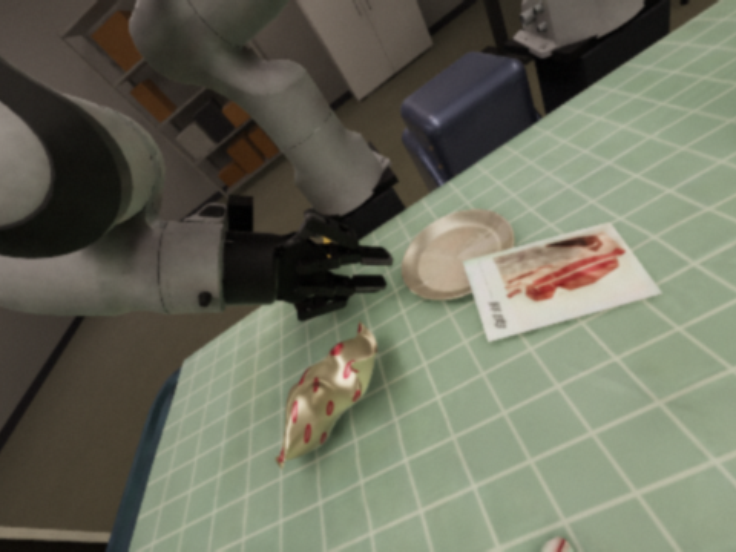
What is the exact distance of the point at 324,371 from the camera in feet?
1.013

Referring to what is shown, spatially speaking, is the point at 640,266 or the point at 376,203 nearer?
the point at 640,266

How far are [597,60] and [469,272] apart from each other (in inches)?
18.24

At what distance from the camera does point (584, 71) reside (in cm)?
53.2

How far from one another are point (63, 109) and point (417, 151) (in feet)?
2.143

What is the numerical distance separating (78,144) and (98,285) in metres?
0.131

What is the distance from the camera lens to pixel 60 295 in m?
0.268

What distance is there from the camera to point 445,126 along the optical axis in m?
0.608

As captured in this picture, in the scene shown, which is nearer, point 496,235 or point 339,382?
point 339,382

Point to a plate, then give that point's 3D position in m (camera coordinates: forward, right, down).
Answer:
(428, 272), at (0.411, 0.078, -0.004)

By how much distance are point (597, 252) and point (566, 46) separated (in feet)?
1.444

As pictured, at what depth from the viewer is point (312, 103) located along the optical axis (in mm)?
508

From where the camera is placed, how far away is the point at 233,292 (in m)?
0.312

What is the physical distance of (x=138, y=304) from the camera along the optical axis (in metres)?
0.295

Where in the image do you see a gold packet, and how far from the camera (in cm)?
[307, 411], 31.4 cm

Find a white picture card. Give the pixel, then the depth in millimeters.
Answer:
(589, 269), 296 millimeters

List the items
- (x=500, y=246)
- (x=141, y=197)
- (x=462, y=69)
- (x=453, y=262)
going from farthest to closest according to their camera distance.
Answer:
(x=462, y=69), (x=453, y=262), (x=500, y=246), (x=141, y=197)

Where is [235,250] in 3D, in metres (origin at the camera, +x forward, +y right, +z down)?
(0.308, -0.120, -0.023)

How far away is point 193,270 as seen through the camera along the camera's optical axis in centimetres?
29.0

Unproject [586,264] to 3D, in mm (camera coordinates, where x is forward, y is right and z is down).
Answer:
(300, 203, -10)
